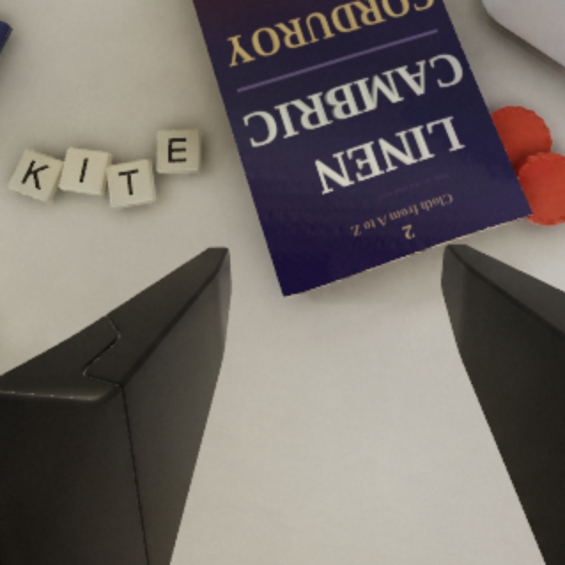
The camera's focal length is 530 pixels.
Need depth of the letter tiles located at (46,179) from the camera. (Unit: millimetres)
Depth: 231 mm.
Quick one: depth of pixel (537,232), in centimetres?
Its depth is about 23.0 cm.
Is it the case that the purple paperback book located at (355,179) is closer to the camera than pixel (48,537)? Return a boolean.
false
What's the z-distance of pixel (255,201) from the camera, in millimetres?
That's 205 mm.
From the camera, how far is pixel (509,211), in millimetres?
Estimated at 202 mm.
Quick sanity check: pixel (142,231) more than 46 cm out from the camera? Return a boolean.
false
